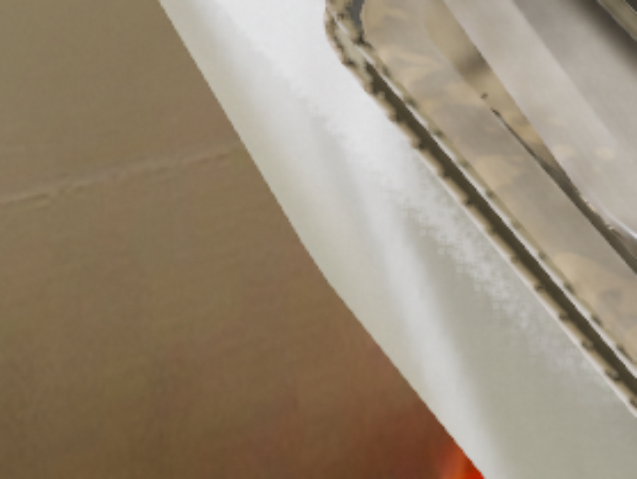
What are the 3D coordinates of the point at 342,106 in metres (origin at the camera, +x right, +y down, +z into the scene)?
(0.007, -0.036, 1.212)

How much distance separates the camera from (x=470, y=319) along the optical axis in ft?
3.829

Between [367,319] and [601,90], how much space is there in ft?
1.210

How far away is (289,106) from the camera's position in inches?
50.20

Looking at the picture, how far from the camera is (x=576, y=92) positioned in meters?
0.952

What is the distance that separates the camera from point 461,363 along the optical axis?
4.003 feet

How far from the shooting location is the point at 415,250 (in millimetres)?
1194

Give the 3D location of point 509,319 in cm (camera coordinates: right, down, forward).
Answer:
(4.8, 2.0, 112.4)

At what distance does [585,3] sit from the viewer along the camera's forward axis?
3.341 ft

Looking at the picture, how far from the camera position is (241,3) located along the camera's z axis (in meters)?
1.278

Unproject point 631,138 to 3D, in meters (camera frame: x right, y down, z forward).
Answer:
(0.069, -0.022, 0.973)

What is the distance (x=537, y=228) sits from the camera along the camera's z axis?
0.953 metres

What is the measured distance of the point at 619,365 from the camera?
92.6 centimetres
